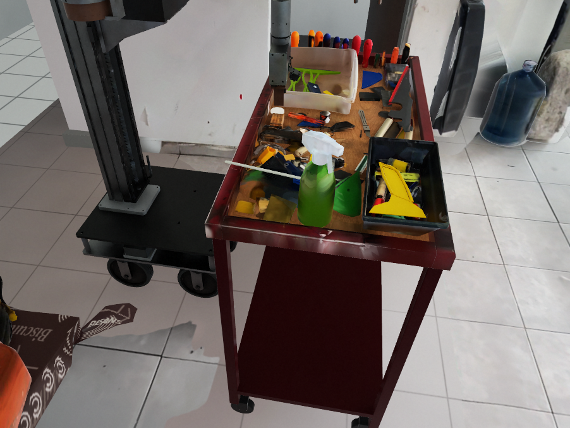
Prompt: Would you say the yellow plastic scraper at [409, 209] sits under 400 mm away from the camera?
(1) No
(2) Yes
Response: 1

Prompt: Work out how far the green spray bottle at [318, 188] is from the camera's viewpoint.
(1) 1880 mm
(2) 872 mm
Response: 2

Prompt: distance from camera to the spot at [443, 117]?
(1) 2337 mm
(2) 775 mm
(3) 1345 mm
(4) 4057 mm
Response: 1

